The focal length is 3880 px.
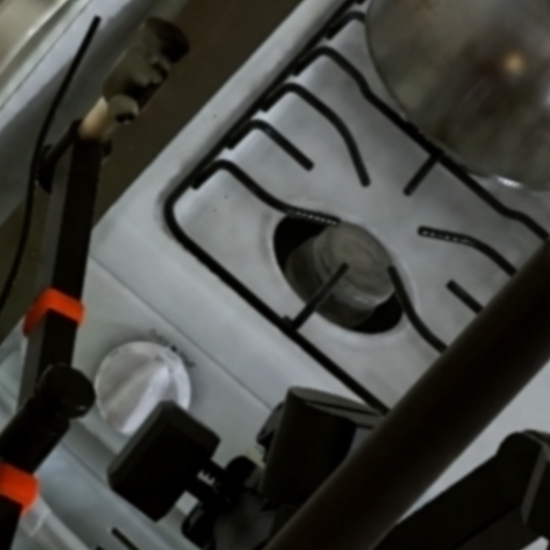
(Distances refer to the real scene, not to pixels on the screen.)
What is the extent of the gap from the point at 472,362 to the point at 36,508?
43.98 inches

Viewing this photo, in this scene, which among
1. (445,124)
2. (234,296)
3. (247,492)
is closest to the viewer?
(247,492)

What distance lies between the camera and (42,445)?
1907 mm

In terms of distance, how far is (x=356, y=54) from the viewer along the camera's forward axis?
270.5cm

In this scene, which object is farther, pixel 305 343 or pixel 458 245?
pixel 458 245

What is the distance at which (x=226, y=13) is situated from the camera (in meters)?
3.071

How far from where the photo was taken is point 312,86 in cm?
265.1

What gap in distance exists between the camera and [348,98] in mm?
2666

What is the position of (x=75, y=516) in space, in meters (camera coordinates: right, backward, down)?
(-0.128, -2.482, 0.155)

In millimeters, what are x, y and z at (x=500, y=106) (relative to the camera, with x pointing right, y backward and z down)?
(149, -2558, -111)

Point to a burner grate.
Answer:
(197, 172)

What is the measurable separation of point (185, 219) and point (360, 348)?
140mm

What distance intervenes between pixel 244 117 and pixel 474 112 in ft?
0.506

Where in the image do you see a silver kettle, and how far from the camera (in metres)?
(456,46), 2.556 metres

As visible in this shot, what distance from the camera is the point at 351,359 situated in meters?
2.486

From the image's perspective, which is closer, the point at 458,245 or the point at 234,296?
the point at 234,296

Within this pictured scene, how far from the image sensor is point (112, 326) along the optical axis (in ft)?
7.937

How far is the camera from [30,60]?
85.21 inches

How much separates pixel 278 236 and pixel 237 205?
103 millimetres
